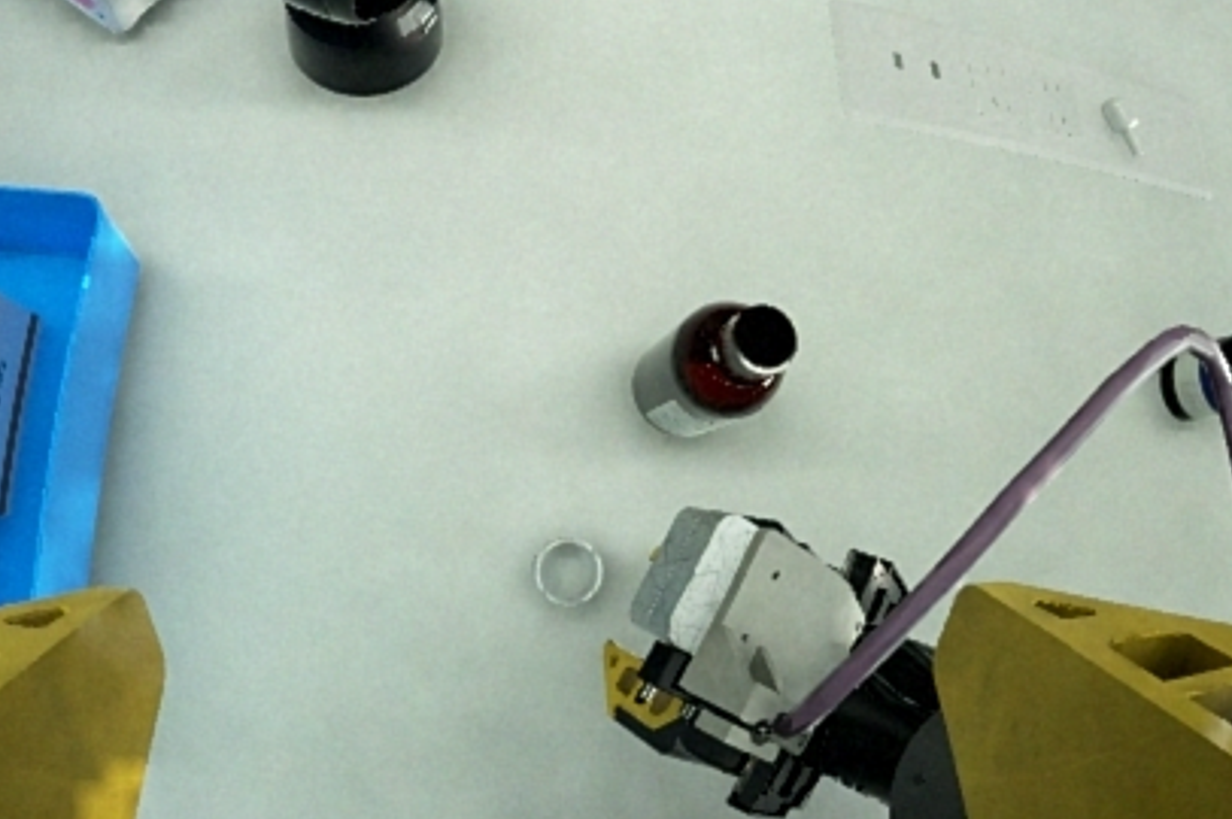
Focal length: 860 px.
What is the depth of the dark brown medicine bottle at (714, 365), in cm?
33.4
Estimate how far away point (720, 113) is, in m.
0.438
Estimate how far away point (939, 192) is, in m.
0.447
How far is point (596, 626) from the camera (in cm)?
39.1
